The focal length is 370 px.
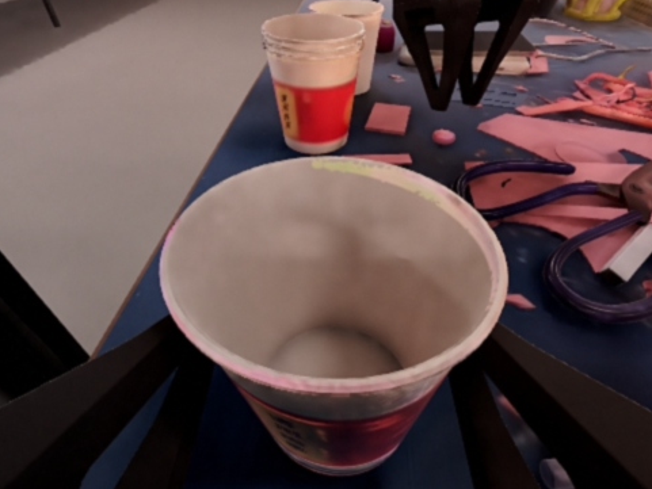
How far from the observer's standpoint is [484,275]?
0.275ft

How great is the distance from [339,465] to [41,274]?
1.396 metres

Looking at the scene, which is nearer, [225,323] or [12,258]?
[225,323]

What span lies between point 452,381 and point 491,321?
0.151 ft

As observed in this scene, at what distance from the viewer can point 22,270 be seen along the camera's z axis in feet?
3.910

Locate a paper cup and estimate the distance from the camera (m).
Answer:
(296, 245), 0.129 m

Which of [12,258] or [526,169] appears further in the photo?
[12,258]

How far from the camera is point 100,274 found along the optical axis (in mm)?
1177

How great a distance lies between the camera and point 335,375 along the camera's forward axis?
0.465 feet

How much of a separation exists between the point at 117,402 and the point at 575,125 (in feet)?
1.287

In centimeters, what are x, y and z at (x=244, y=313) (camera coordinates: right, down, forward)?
(-2.7, 2.3, 12.5)

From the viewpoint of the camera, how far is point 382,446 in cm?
10.2

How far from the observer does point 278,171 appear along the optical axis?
11.1 centimetres

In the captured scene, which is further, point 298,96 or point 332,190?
point 298,96

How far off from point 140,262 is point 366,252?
124.8 centimetres

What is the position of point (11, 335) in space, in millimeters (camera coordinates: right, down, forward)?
(-300, 85, 363)

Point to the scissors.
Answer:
(648, 182)

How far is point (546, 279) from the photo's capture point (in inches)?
7.34

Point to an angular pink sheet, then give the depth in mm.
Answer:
[544, 130], 316 mm

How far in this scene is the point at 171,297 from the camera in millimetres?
74
